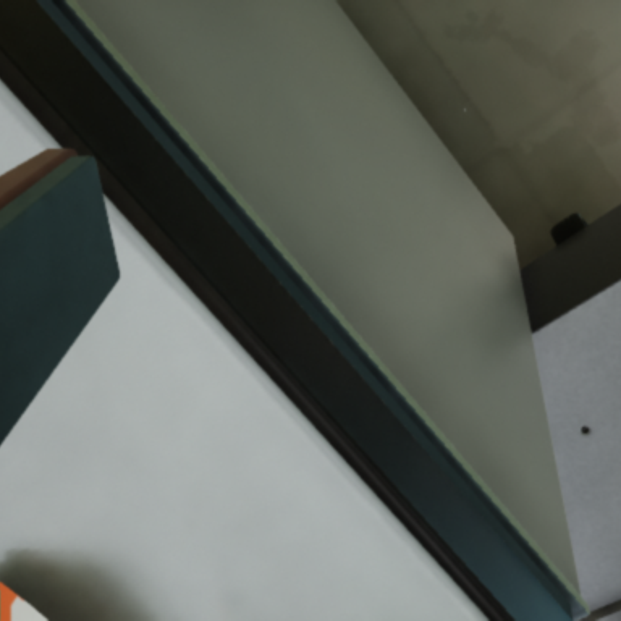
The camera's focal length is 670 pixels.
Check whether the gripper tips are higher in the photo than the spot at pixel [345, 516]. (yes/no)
yes
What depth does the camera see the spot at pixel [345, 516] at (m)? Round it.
~0.26 meters
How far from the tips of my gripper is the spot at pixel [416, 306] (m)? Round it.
~0.31 meters
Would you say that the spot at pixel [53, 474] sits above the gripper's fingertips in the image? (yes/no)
no
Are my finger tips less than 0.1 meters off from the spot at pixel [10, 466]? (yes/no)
no
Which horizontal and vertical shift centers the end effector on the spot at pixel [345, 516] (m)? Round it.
left by 0.01 meters, down by 0.16 meters
